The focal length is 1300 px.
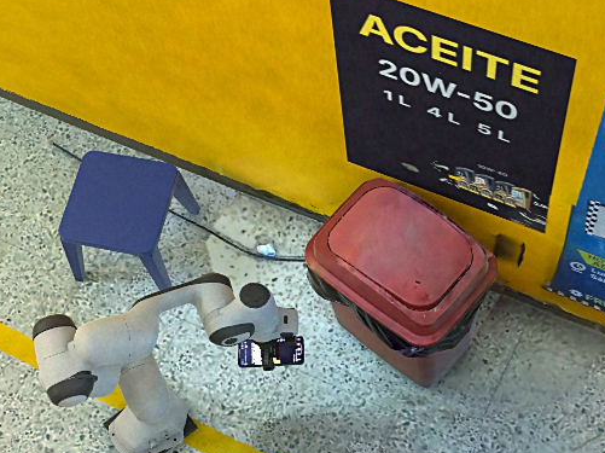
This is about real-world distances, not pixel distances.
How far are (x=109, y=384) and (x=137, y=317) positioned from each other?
10.00 inches

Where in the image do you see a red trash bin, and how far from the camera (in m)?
[437, 256], 3.090 m

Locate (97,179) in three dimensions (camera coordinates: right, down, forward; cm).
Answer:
(-56.6, -13.1, 356.7)

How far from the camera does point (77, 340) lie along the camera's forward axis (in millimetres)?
2867

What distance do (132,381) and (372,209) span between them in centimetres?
72.1

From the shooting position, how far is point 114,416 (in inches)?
138.90

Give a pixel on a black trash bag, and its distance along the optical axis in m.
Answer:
(458, 332), 3.151 m

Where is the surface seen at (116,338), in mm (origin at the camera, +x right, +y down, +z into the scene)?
(-414, 250, 2869)

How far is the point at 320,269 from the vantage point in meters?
3.191

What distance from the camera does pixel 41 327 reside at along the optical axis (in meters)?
2.918

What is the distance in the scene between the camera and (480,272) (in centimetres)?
310.6

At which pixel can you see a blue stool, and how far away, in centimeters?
(127, 209), 351.7 centimeters

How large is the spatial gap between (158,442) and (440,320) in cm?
89.3

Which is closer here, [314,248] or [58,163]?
[314,248]

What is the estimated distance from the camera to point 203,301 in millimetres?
3042

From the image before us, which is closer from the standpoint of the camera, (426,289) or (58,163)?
(426,289)

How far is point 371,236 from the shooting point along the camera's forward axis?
3.123 metres

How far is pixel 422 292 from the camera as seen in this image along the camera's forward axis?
306.2cm

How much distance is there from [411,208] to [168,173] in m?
0.755
